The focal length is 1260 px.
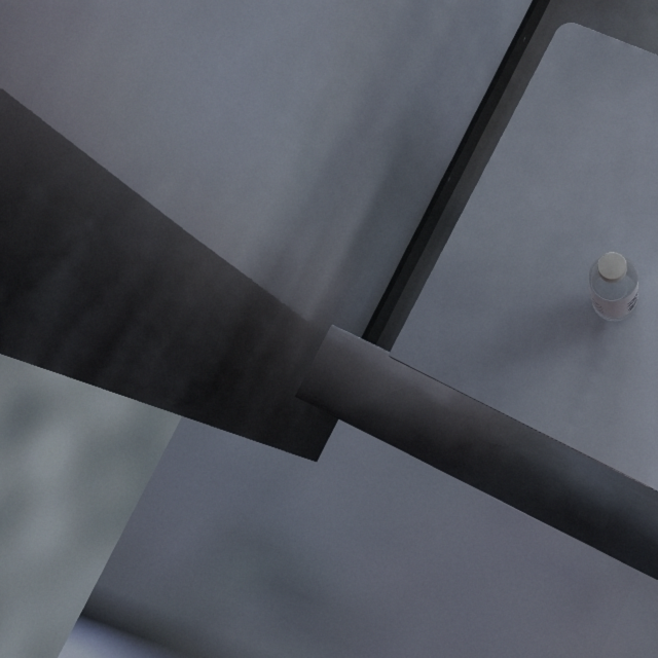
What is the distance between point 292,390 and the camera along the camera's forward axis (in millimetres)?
2395

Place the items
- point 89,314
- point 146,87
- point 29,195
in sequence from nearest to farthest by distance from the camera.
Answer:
point 29,195 < point 146,87 < point 89,314

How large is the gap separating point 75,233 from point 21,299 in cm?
10.1

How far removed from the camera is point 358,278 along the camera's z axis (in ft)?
8.067

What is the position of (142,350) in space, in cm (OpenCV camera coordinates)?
(-25.5, 2.9, 172.4)

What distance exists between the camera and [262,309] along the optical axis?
2.069m

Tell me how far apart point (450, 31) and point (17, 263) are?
1203 millimetres

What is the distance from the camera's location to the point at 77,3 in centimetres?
124.5

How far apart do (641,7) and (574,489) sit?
1.118m

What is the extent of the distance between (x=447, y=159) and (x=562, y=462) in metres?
0.726

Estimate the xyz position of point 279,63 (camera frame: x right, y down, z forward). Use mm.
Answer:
(-68, -361, 1716)

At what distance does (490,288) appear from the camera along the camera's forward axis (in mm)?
1953

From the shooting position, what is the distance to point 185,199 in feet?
5.392

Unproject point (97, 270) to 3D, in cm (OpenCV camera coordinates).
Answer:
(-27.8, -7.0, 151.5)

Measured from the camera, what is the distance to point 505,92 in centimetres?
277.6

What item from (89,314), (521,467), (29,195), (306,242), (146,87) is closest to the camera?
(29,195)

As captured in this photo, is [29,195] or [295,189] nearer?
[29,195]

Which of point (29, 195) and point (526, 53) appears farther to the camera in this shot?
point (526, 53)

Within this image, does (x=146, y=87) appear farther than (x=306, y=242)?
No

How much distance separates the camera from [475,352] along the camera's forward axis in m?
1.940

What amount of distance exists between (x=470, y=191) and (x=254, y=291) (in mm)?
898

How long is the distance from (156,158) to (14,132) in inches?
11.79

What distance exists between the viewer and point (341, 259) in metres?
2.320
